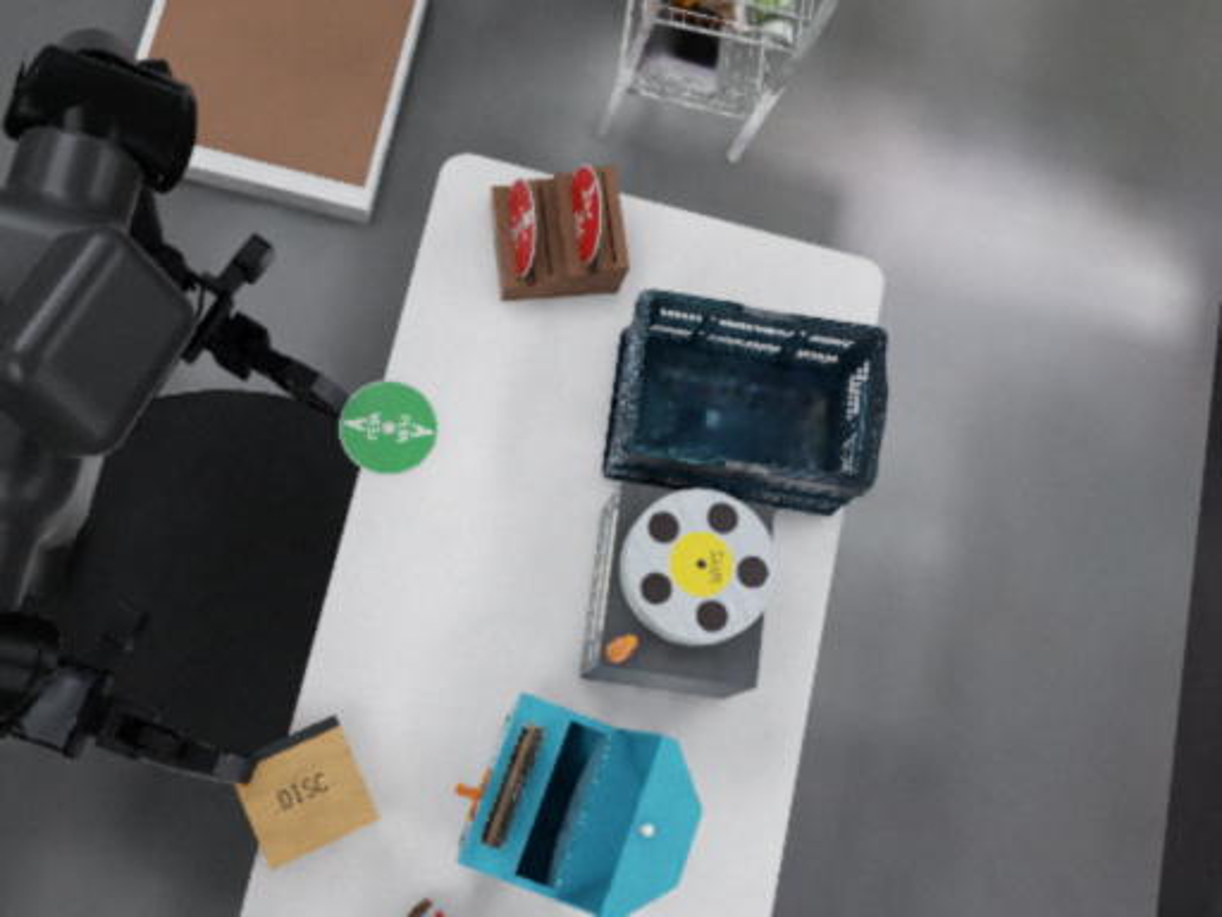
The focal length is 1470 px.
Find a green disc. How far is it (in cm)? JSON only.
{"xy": [361, 421], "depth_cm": 180.4}
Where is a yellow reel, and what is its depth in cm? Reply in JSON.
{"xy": [702, 562], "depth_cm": 162.2}
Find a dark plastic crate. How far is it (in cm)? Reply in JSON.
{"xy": [690, 388], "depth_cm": 187.7}
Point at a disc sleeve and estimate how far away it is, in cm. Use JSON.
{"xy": [316, 801], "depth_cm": 164.6}
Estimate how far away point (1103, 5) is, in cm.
300.6
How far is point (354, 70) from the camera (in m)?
2.646
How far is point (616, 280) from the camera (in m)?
1.849
